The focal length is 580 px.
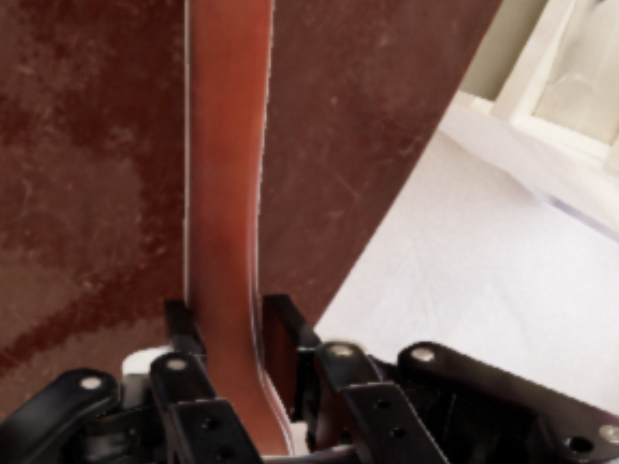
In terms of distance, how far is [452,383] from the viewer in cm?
12.2

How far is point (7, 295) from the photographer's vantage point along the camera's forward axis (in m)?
0.24

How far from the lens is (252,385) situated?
0.561ft

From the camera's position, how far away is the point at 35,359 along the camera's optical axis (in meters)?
0.26

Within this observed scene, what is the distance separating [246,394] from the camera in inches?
6.75

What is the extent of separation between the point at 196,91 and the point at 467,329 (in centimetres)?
140.7

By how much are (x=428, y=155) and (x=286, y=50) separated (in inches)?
39.78

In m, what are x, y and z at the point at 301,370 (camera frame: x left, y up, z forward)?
(0.001, -0.033, 0.138)

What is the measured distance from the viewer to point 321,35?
0.799 ft

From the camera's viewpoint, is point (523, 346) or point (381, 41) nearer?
point (381, 41)

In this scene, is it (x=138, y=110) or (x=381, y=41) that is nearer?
(x=138, y=110)

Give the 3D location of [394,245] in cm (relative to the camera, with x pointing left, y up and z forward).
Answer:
(-18.5, -3.0, 126.8)

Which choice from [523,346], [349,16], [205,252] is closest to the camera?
[205,252]

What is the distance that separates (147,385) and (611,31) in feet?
2.17

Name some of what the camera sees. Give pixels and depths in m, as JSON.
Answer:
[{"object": "wooden coat hanger", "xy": [226, 5], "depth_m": 0.125}]

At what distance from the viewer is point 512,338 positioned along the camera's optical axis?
1515 millimetres

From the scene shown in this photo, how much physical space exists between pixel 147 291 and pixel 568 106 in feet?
1.76

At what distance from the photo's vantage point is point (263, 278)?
0.28 m
